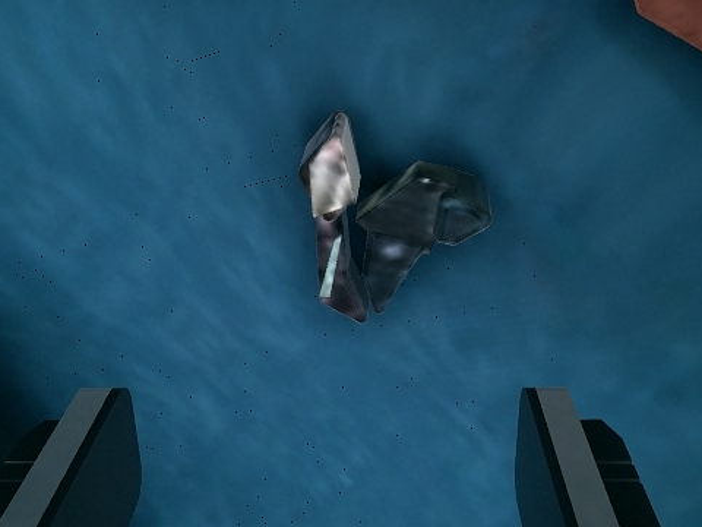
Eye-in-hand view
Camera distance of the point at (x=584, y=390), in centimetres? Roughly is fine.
Roughly 25 centimeters.
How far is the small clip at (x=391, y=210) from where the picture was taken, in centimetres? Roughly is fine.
Roughly 22 centimeters.
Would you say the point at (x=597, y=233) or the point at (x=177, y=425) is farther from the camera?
The point at (x=177, y=425).
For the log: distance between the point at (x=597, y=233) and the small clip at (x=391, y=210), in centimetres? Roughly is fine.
Roughly 6 centimeters.
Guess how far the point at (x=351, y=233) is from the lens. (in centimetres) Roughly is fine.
Roughly 24 centimeters.
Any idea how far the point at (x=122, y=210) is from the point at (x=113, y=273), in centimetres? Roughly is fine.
Roughly 2 centimeters.
